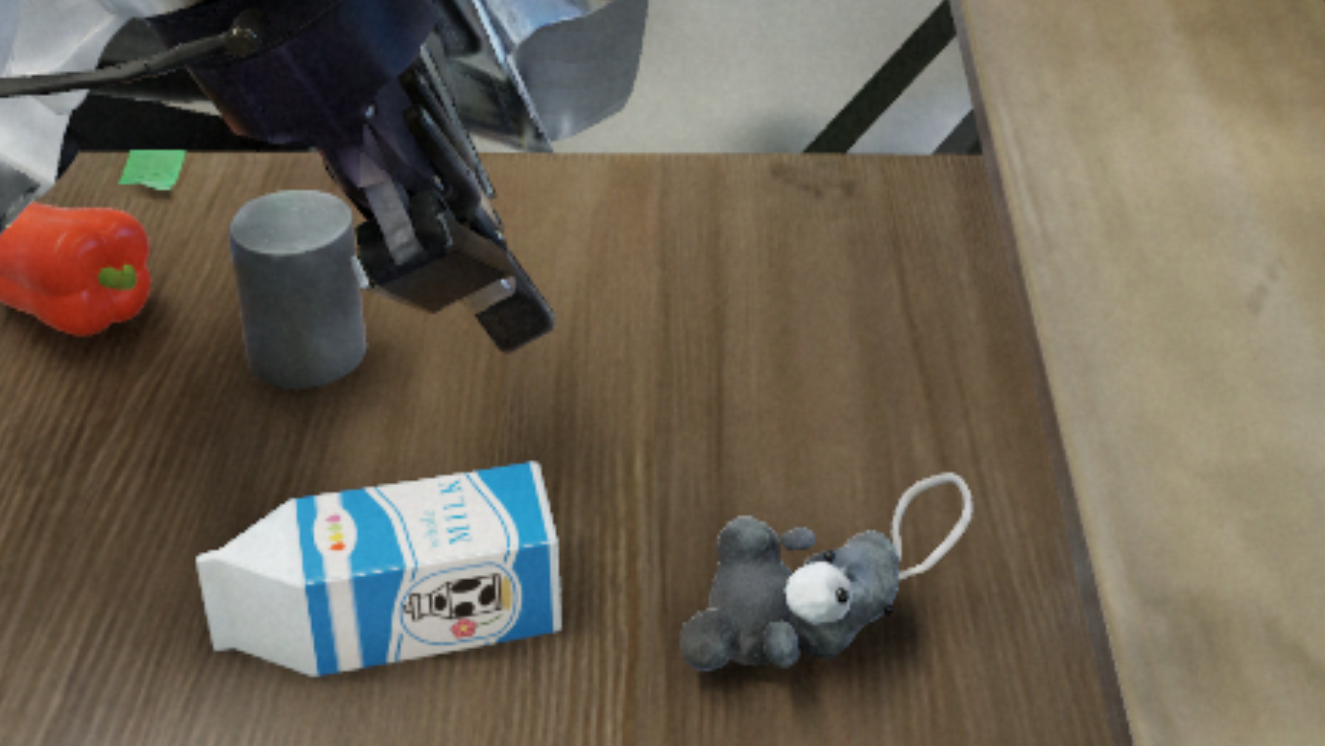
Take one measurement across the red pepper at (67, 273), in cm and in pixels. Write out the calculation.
True size ≈ 4.5 cm
Edges: (63, 330), (72, 210)
Size in the image = √((72 − 63)² + (330 − 210)²) = 120 px
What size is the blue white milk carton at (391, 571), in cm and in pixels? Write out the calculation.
True size ≈ 11.0 cm
Edges: (204, 606), (558, 541)
Size in the image = √((558 − 204)² + (606 − 541)²) = 360 px
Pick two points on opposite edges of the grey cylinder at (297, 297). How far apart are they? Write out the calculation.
True size ≈ 7.4 cm
Edges: (286, 190), (308, 388)
Size in the image = √((308 − 286)² + (388 − 190)²) = 199 px
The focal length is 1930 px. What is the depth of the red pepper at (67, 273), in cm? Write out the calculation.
Distance = focal length × true size / size in the image = 1930 × 4.5 / 120 = 72.4 cm
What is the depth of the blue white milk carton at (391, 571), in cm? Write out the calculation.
Distance = focal length × true size / size in the image = 1930 × 11.0 / 360 = 59.0 cm
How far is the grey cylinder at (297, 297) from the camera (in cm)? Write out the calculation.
Distance = focal length × true size / size in the image = 1930 × 7.4 / 199 = 71.8 cm
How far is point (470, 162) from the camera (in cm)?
64.8
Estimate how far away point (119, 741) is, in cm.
57.3
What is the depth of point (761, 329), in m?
0.766
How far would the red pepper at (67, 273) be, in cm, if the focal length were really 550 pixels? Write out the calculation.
Distance = focal length × true size / size in the image = 550 × 4.5 / 120 = 20.6 cm
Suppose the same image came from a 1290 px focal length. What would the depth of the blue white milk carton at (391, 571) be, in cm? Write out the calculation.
Distance = focal length × true size / size in the image = 1290 × 11.0 / 360 = 39.4 cm
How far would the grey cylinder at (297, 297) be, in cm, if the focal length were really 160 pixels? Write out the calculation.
Distance = focal length × true size / size in the image = 160 × 7.4 / 199 = 5.9 cm
